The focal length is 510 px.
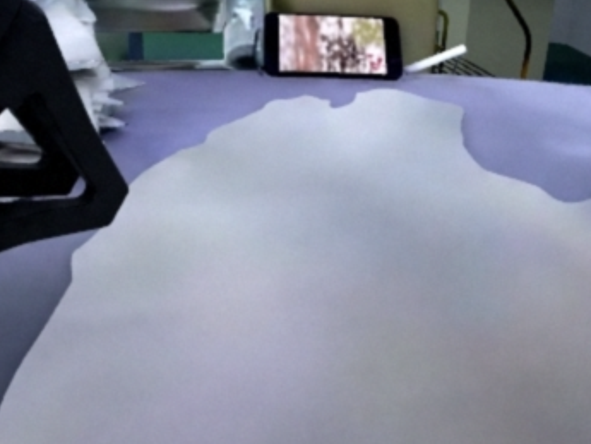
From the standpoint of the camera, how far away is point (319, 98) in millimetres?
512

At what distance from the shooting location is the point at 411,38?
0.620 m

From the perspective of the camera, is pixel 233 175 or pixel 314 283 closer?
pixel 314 283

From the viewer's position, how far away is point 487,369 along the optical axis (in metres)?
0.213

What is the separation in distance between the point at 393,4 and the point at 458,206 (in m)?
0.364

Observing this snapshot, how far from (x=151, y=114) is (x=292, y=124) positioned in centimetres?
13.2

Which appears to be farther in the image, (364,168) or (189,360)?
(364,168)

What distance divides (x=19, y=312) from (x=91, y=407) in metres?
0.074

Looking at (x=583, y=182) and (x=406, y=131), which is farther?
(x=406, y=131)

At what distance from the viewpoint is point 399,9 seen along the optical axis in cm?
59.6

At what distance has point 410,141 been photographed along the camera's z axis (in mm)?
422

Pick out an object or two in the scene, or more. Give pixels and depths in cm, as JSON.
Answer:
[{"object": "black smartphone", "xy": [353, 54], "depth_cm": 57.1}]

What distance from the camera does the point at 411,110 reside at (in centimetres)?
48.8

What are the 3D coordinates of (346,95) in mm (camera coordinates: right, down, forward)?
(57, -132, 527)

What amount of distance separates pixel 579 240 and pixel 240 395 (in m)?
0.242

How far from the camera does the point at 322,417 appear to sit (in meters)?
0.189

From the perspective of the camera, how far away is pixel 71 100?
0.357ft

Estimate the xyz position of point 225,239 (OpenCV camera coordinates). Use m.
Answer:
(-0.039, 0.010, 0.285)
